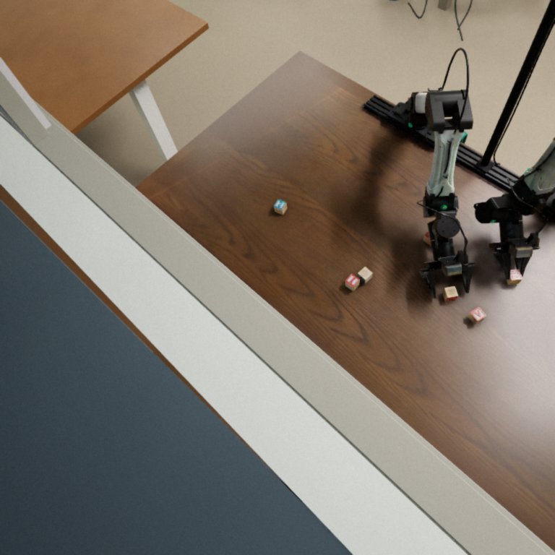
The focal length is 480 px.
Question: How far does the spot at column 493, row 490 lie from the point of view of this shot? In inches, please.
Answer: 42.8

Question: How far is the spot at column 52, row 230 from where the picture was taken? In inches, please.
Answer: 44.4

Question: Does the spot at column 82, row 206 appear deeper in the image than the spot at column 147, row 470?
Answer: Yes.

